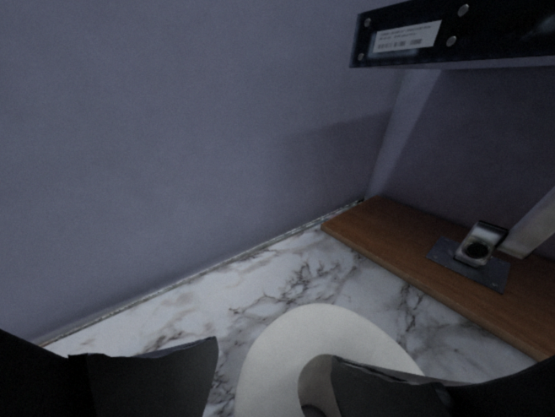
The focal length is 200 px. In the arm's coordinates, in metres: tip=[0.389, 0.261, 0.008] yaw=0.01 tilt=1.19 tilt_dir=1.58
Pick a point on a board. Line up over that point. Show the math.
Board: at (456, 275)
Spot straight below the gripper: (273, 379)
Error right in the picture ≈ 0.288 m
Error up in the picture ≈ 0.165 m
Picture right, in the arm's axes = (cos(yaw), sin(yaw)) = (cos(0.01), sin(0.01)) = (1.000, 0.010)
Picture up, in the arm's axes = (-sin(yaw), cos(yaw)) = (-0.010, 1.000)
Move = error right × picture right + error up × picture up = 0.288 × (1.000, 0.010) + 0.165 × (-0.010, 1.000) = (0.286, 0.168) m
New position = tip + move = (0.389, 0.261) + (0.286, 0.168) = (0.675, 0.429) m
Length of the move = √(0.286² + 0.168²) = 0.332 m
Already lined up (within 0.02 m)? 0.332 ≥ 0.02, so no
